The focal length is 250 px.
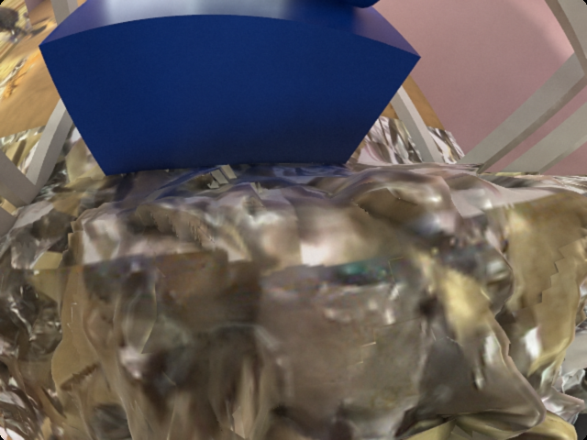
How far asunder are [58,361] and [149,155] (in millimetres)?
377

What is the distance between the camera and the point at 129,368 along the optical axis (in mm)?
110

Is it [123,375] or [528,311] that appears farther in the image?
[528,311]

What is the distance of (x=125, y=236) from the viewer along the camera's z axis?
0.211 metres

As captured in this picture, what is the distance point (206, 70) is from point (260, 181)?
172mm

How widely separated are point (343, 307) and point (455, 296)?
0.080m

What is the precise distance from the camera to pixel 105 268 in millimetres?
199

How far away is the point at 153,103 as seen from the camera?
0.305 meters

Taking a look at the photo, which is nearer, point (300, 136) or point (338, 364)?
point (338, 364)

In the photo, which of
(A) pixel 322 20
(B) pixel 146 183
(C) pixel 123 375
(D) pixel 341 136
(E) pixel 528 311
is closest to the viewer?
(C) pixel 123 375

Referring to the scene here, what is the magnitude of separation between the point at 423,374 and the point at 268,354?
0.331 ft

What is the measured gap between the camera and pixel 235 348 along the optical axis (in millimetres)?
131

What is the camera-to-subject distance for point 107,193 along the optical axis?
369mm

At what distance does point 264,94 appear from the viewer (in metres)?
0.342

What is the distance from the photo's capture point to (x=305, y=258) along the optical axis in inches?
6.40

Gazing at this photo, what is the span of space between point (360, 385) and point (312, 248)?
0.095 meters

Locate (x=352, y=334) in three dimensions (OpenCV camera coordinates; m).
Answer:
(0.036, 0.070, 0.140)

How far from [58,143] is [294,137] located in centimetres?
59.8

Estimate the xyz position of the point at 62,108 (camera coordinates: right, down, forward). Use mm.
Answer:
(-615, -297, 419)

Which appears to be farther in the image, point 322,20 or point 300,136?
point 300,136

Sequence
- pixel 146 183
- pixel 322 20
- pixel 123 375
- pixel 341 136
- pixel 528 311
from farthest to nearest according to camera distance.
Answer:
pixel 341 136
pixel 146 183
pixel 322 20
pixel 528 311
pixel 123 375

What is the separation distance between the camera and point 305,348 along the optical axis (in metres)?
0.141

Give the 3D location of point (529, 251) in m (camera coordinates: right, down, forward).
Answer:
(0.201, 0.027, 0.145)
